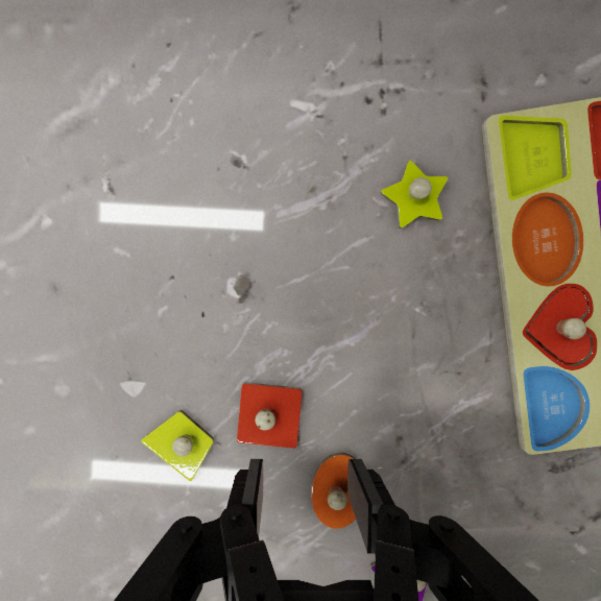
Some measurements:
in my own camera frame should I move up or down so I'm pointing straight at pixel 11,537
Answer: down
Is pixel 11,537 leftward or rightward of the gripper?
Answer: left
How far ahead of your fingertips is pixel 11,537, counting only the way the gripper faces?
Answer: approx. 5.4 cm
